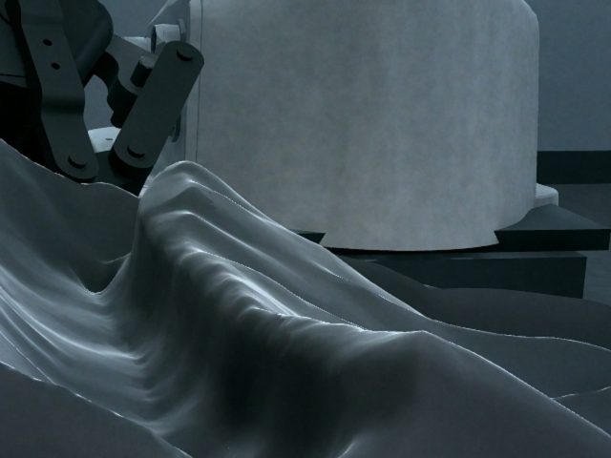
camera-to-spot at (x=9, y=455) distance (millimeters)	250
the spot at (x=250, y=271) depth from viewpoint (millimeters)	403
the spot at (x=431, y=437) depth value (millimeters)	267
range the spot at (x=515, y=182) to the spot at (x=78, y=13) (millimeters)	285
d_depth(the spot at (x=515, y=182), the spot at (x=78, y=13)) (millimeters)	243
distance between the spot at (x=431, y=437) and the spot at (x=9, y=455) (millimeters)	53
